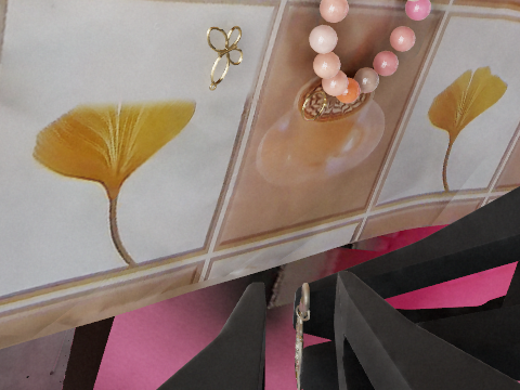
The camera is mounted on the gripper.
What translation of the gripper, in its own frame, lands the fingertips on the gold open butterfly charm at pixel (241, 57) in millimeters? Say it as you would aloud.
Left thirteen millimetres, up nineteen millimetres and forward one hundred two millimetres
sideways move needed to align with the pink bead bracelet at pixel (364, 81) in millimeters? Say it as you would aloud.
Right thirty-three millimetres
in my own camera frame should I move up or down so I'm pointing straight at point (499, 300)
Down
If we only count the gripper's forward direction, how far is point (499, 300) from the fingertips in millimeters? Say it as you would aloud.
Forty-three millimetres
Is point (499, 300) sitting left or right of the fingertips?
Right
